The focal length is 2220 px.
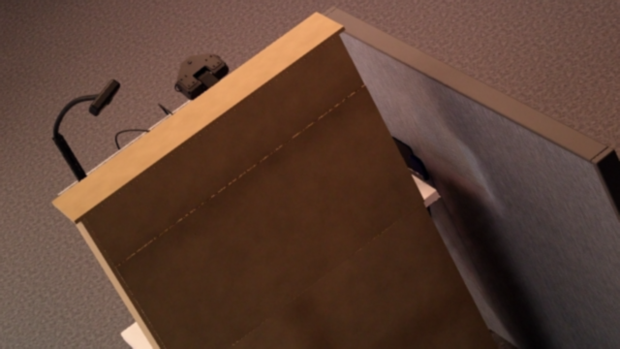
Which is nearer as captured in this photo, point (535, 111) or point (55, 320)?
point (535, 111)

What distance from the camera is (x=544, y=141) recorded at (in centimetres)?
401.1

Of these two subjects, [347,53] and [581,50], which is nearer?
[347,53]

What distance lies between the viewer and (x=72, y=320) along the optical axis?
592.0cm

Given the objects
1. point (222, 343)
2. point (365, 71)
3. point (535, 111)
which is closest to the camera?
point (535, 111)

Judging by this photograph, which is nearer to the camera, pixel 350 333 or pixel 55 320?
pixel 350 333

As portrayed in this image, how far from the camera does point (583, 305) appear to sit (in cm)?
441.8

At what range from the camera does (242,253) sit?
14.101 feet

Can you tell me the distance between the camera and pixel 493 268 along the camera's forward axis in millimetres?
4782

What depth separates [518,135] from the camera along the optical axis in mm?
4111

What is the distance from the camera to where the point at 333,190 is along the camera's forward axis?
14.280 feet

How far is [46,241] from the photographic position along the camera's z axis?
6308mm

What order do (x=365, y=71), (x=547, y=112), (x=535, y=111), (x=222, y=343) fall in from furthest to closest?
(x=547, y=112) > (x=365, y=71) > (x=222, y=343) > (x=535, y=111)

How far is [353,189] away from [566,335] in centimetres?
61.0

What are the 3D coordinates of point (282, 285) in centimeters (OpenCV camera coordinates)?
(-5.4, 21.9, 436.5)

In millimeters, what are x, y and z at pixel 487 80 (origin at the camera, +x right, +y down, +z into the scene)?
(479, -252, 5973)

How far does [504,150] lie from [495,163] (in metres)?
0.095

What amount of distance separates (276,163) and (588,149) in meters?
0.668

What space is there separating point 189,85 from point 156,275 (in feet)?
1.496

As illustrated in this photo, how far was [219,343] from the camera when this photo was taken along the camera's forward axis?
433.7cm

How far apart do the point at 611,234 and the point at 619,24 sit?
1.980 metres

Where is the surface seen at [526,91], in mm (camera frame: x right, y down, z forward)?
(572, -219, 5849)

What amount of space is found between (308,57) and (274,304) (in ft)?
1.652
